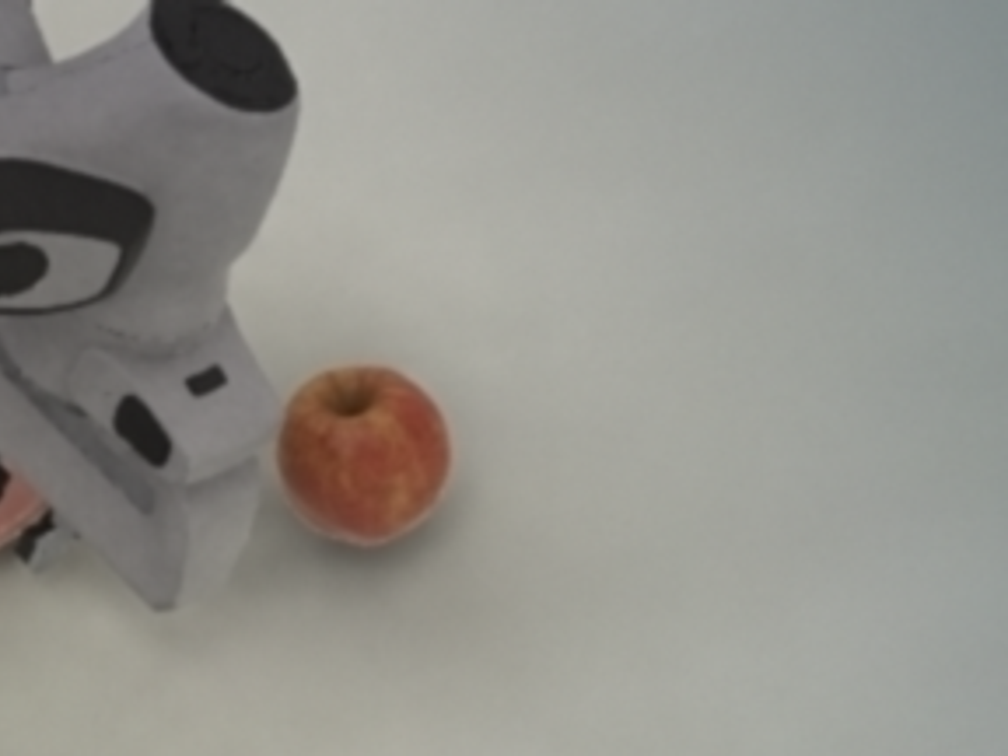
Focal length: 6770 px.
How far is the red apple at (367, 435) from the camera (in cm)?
294.5
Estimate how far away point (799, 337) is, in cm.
299.7
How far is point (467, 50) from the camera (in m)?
3.138
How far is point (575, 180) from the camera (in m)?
3.076
